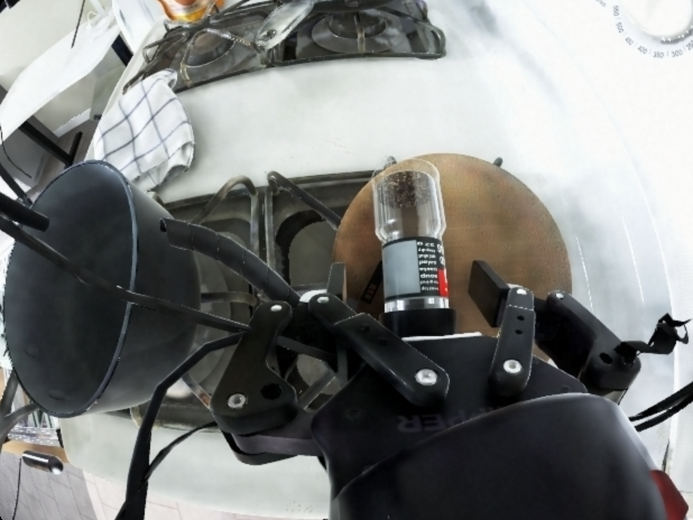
Of the pair pixel (x=86, y=445) and the glass spice jar at pixel (x=414, y=240), the one farther out is pixel (x=86, y=445).
The picture puts the burner grate at pixel (x=157, y=59) at a depth of 0.29 metres.
In camera coordinates, the checkered white dish towel at pixel (x=158, y=121) has a depth of 0.26 metres.
The camera depth at pixel (x=517, y=279) is 0.18 metres.
Seen from the camera, of pixel (x=195, y=113) and pixel (x=232, y=24) the further one is pixel (x=232, y=24).
Along the camera's viewing axis, pixel (x=247, y=433) is 0.07 metres out.
The z-distance from the camera to pixel (x=398, y=391) is 0.08 metres.
The camera sees pixel (x=447, y=370) at a depth of 0.08 metres.
